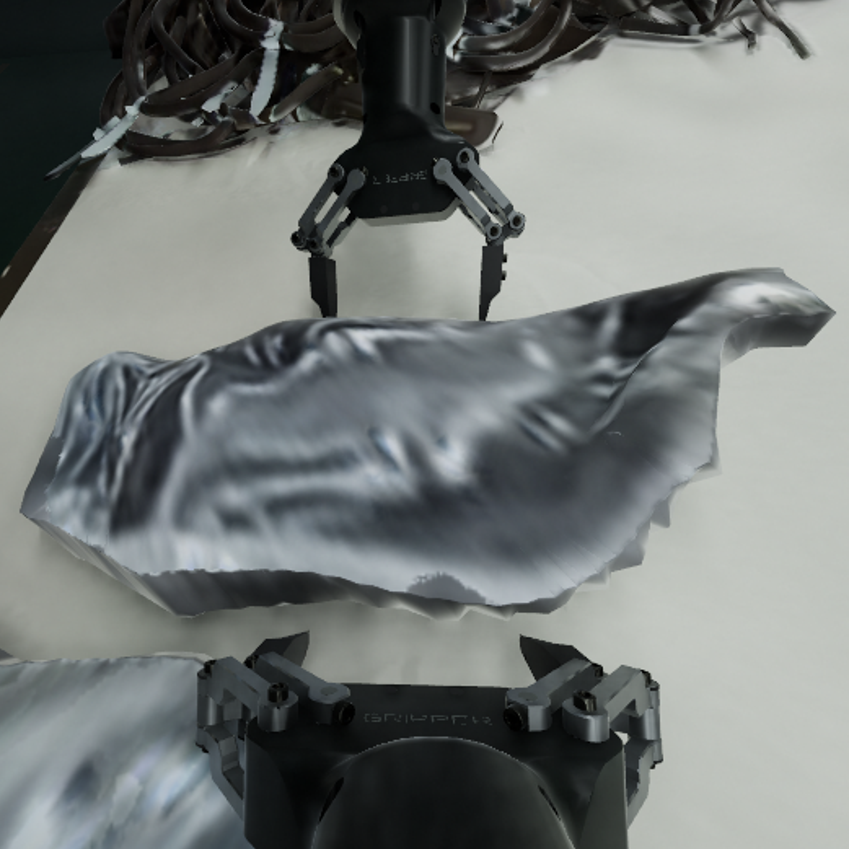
pre-approach fingertip alignment for the surface at [131, 400]: left: 0.17 m; up: 0.13 m
left or right from the fingertips to the surface at [431, 211]: right
the surface at [431, 211] observed depth: 0.25 m
lateral correction for the surface at [372, 318]: left: 0.02 m
fingertip plane to the surface at [372, 318]: 0.01 m
up/down move to align with the surface at [431, 211] (tool frame): up: 0.24 m
